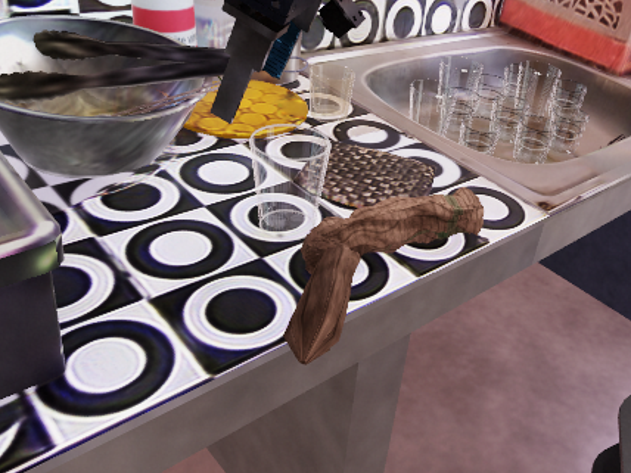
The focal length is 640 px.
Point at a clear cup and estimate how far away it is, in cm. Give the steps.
Location: (301, 152)
Opposite edges: (290, 123), (290, 240)
Size in pixels = 240 - 123 = 117 px
Physical size: about 10.7 cm
Distance = focal length * physical size / size in pixels = 640 * 10.7 / 117 = 58.5 cm
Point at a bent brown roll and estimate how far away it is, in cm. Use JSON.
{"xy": [403, 215], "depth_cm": 55.6}
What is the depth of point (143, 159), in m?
0.627
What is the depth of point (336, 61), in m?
1.016
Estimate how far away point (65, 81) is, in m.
0.619
